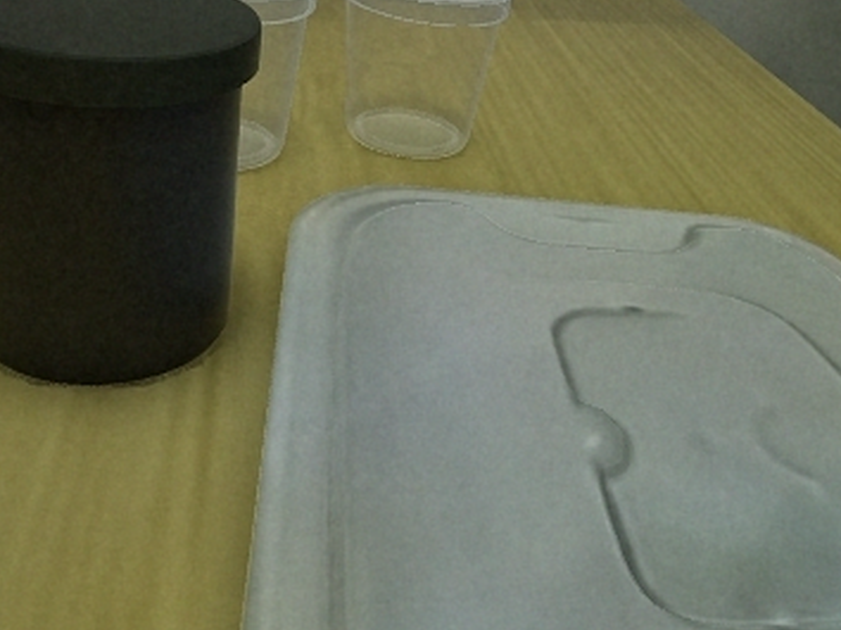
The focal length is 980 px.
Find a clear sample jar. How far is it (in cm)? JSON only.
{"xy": [450, 32], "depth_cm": 31.3}
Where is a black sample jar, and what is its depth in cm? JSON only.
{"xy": [138, 267], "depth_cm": 19.6}
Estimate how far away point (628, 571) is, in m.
0.17
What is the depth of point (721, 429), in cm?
20.9
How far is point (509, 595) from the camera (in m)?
0.16
